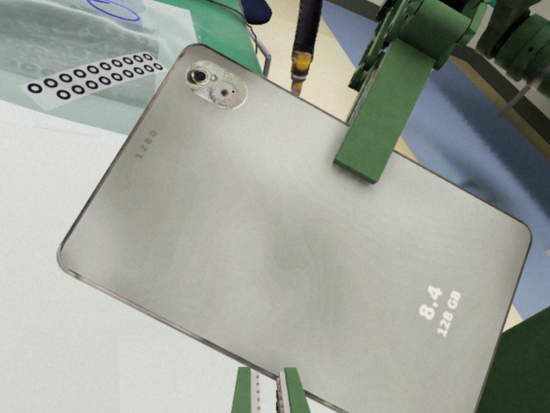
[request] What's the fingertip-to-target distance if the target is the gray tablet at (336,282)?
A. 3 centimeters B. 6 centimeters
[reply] B
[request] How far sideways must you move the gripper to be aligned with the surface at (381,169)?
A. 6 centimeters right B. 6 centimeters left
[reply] A
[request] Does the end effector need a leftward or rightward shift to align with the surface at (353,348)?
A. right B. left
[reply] A
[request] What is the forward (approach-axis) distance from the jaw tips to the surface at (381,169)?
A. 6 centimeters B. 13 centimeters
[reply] A
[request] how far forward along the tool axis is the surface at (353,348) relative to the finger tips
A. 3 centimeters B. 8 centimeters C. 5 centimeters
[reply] A
